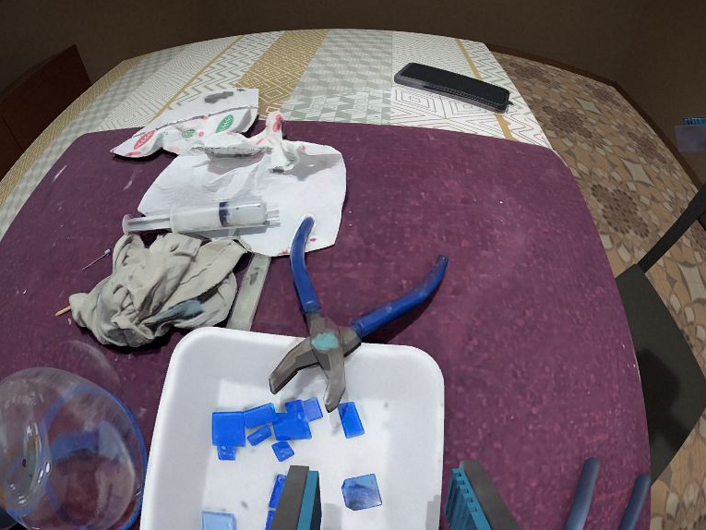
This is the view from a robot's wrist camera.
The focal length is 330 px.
Find the depth of the blue handled pliers at x=317, y=347.
A. 16.7 cm
B. 27.0 cm
A.
Please report the distance between the lens and the black phone at x=489, y=99.
A. 136.7 cm
B. 263.6 cm
C. 36.7 cm
D. 70.9 cm
C.
depth of the bright blue tile at x=262, y=418
A. 16.4 cm
B. 26.0 cm
A.
What is the true 3D distance from the blue handled pliers at x=317, y=347 to the bright blue tile at x=262, y=418?
A. 2.6 cm
B. 11.1 cm
C. 1.2 cm
D. 5.3 cm
D.
